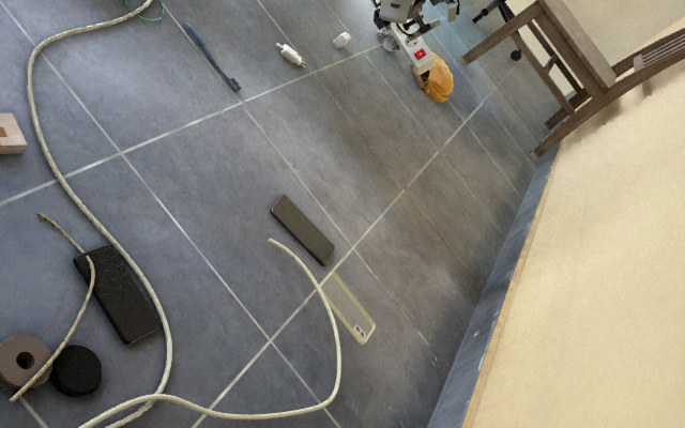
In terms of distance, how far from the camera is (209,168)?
127.7 cm

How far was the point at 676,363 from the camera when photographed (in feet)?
3.24

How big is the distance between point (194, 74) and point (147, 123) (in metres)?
0.23

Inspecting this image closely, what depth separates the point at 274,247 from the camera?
129.5 centimetres

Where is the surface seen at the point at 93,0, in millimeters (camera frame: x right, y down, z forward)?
(-474, -407, 1290)

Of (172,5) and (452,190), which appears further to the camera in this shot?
(452,190)

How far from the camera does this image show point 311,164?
1563 mm

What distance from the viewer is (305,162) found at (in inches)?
60.90

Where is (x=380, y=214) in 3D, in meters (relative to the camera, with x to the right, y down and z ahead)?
(0.094, 0.001, 1.677)

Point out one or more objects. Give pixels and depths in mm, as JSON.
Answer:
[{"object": "wooden chair", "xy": [577, 47], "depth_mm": 2738}, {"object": "black rectangular slab", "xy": [128, 306], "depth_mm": 959}, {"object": "dark smartphone", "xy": [280, 208], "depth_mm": 1364}, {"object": "off-white cord", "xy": [160, 312], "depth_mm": 1000}, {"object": "clear phone case", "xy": [346, 303], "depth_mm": 1368}]

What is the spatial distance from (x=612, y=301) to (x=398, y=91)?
3.693 ft

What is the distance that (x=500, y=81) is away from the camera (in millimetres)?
3281

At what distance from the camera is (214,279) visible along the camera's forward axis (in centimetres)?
113.1

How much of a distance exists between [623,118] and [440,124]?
849mm

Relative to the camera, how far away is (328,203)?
4.995 feet

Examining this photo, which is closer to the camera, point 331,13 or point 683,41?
point 331,13

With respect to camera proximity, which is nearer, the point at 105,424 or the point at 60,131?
the point at 105,424

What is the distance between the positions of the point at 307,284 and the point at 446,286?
542 mm
